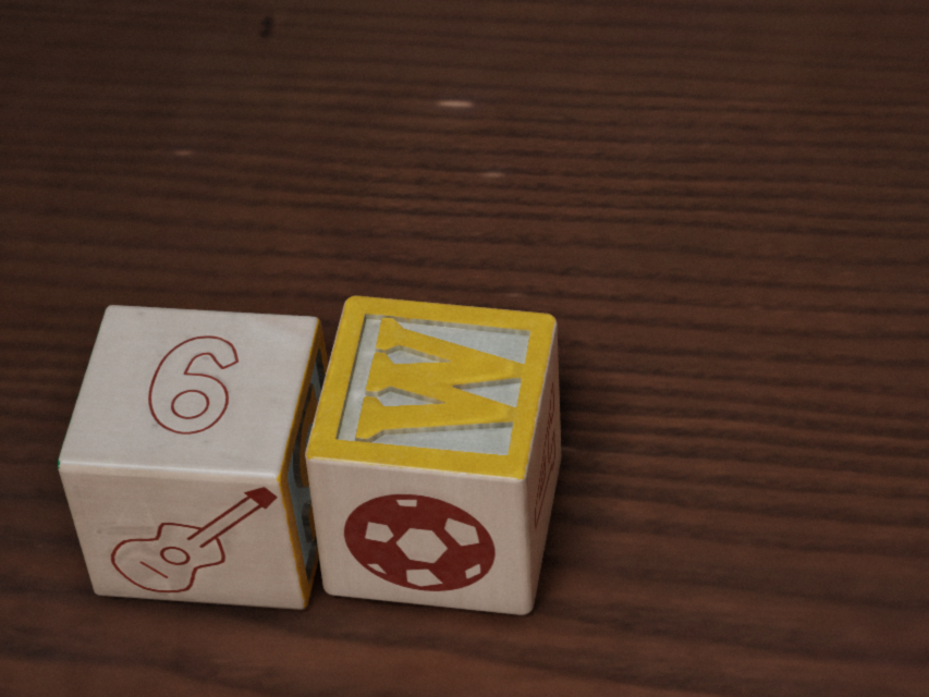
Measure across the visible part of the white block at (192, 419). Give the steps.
Actual span ~ 4.0 cm
Edges: (183, 601), (199, 310)
Apparent span = sqrt((199 - 183)**2 + (601 - 310)**2) = 291 px
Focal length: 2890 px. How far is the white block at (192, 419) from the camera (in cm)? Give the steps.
Distance from the camera = focal length * actual span / apparent span = 2890 * 4.0 / 291 = 39.7 cm
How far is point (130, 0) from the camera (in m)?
0.49
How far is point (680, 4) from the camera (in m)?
0.48
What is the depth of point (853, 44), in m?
0.47
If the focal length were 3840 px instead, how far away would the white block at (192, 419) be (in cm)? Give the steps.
Distance from the camera = focal length * actual span / apparent span = 3840 * 4.0 / 291 = 52.8 cm
